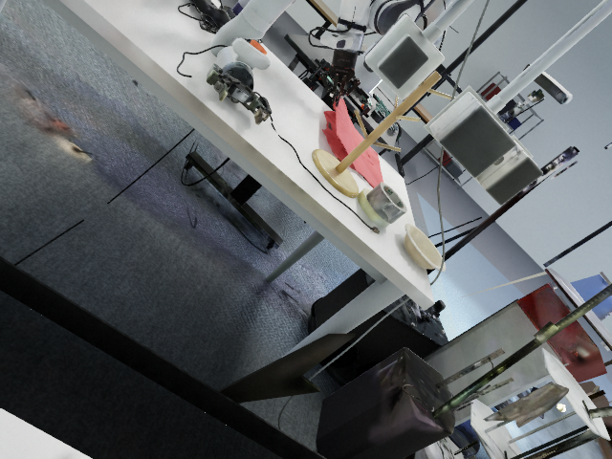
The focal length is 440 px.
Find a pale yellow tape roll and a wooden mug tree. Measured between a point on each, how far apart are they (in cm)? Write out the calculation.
Pale yellow tape roll: at (383, 224), depth ~ 113.6 cm
Wooden mug tree: at (325, 163), depth ~ 111.7 cm
Difference in the image plane ~ 21.9 cm
Depth difference = 113.6 - 111.7 = 1.9 cm
Distance = sqrt(difference in the image plane**2 + depth difference**2) = sqrt(21.9**2 + 1.9**2) = 22.0 cm
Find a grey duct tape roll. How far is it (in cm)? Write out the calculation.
Location: (386, 207)
Edge pixels: (372, 189), (400, 216)
Apparent size = sqrt((400 - 372)**2 + (216 - 189)**2) = 39 px
True size ~ 10.0 cm
Depth = focal length * true size / apparent size = 440 * 10.0 / 39 = 112.8 cm
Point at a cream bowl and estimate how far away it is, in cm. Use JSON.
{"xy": [421, 256], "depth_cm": 112.9}
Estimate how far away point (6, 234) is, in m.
1.216
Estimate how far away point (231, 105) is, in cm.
96.0
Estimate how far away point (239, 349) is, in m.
1.560
